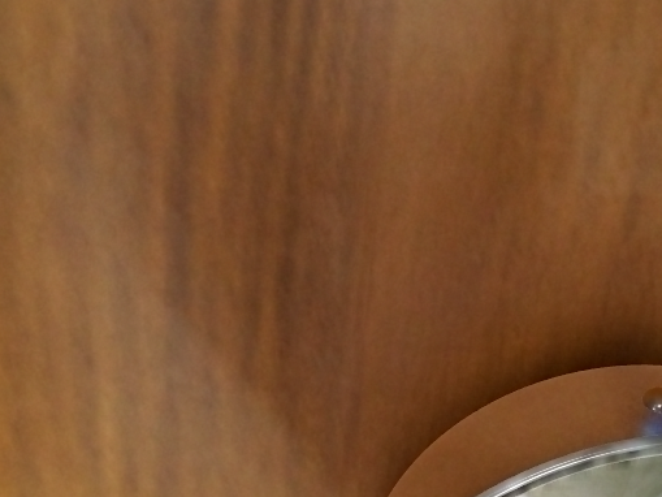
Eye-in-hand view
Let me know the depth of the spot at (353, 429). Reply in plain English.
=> Looking through the camera, the spot at (353, 429) is about 16.4 centimetres away.
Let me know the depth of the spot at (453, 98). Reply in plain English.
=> Looking through the camera, the spot at (453, 98) is about 13.6 centimetres away.
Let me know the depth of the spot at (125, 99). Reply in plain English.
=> Looking through the camera, the spot at (125, 99) is about 13.6 centimetres away.
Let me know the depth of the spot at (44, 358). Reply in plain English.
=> Looking through the camera, the spot at (44, 358) is about 15.7 centimetres away.
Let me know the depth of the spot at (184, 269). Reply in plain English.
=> Looking through the camera, the spot at (184, 269) is about 14.9 centimetres away.
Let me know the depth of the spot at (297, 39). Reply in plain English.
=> Looking through the camera, the spot at (297, 39) is about 13.2 centimetres away.
